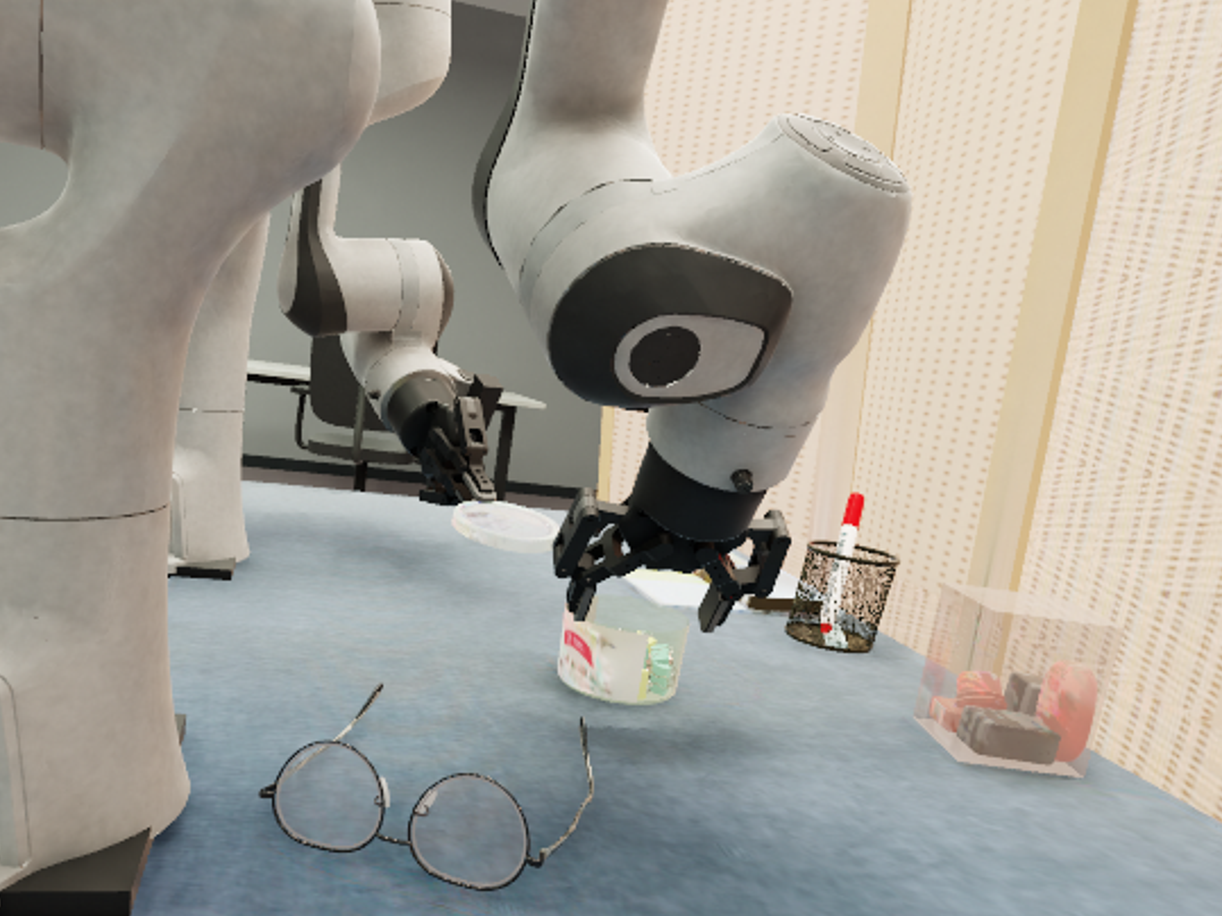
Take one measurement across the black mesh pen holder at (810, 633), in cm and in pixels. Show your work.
True size ≈ 8.0 cm
Opposite edges: (798, 585), (883, 608)
Size in pixels = √((883 − 798)² + (608 − 585)²) = 88 px
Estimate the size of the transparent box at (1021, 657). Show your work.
True size ≈ 13.0 cm
Opposite edges: (997, 766), (1036, 594)
Size in pixels = √((1036 − 997)² + (766 − 594)²) = 176 px
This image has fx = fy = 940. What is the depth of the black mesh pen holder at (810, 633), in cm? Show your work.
Distance = focal length × true size ÷ size in pixels = 940 × 8.0 ÷ 88 = 85.5 cm
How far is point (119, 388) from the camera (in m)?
0.360
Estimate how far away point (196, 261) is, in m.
0.373
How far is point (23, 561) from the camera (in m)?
0.352
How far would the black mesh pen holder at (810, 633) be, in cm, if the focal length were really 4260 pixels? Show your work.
Distance = focal length × true size ÷ size in pixels = 4260 × 8.0 ÷ 88 = 387.3 cm
